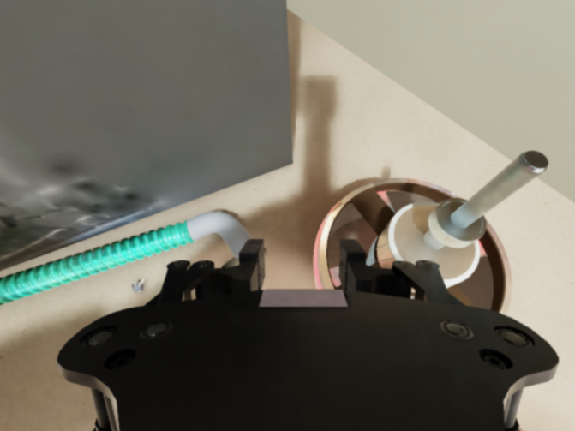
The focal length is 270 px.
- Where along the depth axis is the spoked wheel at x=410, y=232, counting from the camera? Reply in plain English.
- In this image, the depth of the spoked wheel at x=410, y=232 is roughly 167 millimetres.
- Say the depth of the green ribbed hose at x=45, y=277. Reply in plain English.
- The green ribbed hose at x=45, y=277 is at a depth of 254 millimetres.
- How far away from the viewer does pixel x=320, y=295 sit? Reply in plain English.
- The range from the camera to pixel x=320, y=295 is 66 millimetres.
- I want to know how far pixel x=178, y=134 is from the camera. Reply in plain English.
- The camera is separated from pixel x=178, y=134 by 232 millimetres.
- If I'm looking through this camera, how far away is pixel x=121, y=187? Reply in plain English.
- From the viewpoint of this photo, pixel x=121, y=187 is 255 millimetres away.
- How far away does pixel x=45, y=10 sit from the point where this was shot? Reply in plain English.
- From where the picture was taken, pixel x=45, y=10 is about 143 millimetres away.
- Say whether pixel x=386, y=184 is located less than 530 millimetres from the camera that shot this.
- yes
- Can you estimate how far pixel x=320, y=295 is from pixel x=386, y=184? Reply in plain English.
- The segment joining pixel x=386, y=184 and pixel x=320, y=295 has a length of 179 millimetres.
